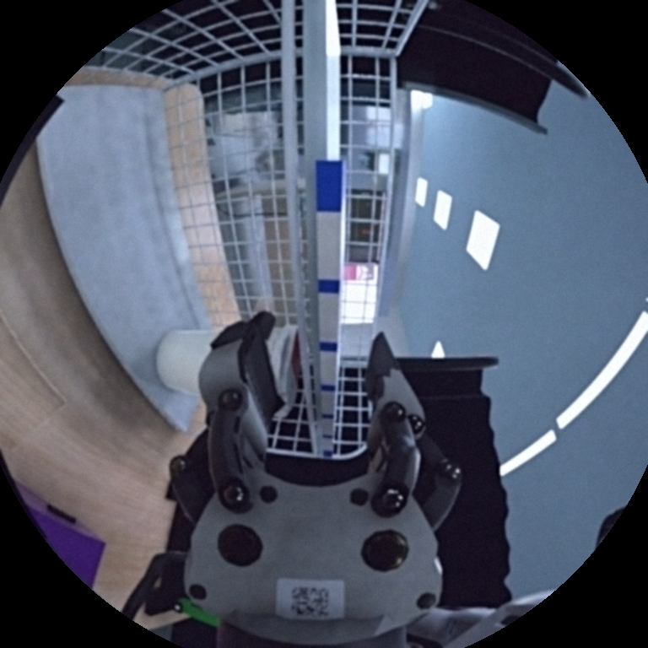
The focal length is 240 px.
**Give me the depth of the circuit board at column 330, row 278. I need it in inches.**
about 2.9 in

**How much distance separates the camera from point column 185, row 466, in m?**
about 0.065 m

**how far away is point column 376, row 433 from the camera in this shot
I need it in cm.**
about 8.6 cm

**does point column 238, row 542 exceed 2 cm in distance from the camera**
yes

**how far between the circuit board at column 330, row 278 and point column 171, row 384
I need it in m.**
about 0.237 m

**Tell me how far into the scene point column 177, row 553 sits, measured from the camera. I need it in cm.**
about 6.0 cm

